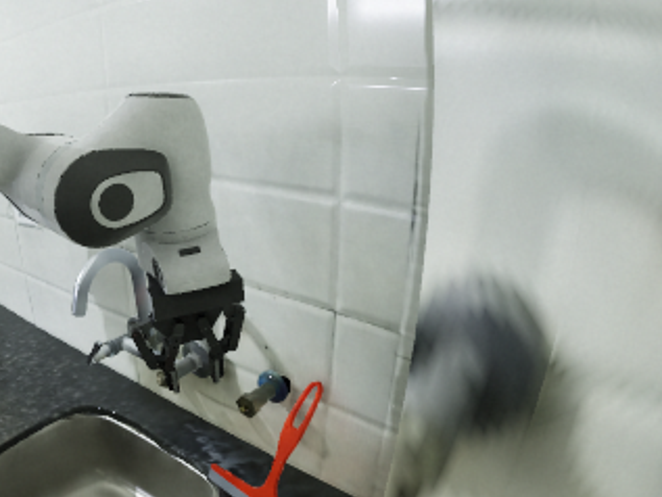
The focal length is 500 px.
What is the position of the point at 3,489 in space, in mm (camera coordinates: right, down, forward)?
(-609, 466, 733)

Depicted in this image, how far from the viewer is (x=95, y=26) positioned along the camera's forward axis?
750 millimetres

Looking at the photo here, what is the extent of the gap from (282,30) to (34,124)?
66.7 centimetres

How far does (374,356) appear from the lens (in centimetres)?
64.4

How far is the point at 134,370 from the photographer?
38.08 inches

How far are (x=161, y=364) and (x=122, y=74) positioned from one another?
19.65 inches

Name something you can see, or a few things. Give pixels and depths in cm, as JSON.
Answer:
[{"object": "valve", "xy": [257, 397], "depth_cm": 70.9}]

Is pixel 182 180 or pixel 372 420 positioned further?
pixel 372 420

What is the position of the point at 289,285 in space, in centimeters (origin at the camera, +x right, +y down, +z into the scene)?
(-5.8, 5.0, 69.1)

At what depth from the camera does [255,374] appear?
0.777 m

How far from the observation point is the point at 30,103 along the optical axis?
915 millimetres

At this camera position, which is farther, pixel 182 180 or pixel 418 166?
pixel 418 166

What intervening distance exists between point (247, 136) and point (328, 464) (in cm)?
50.6

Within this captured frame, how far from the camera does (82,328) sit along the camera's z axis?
1039 millimetres

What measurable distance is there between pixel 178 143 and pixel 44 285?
34.53 inches

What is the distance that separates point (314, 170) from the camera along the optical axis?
621 mm

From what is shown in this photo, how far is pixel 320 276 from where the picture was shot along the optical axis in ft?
2.163

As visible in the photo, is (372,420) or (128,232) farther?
(372,420)
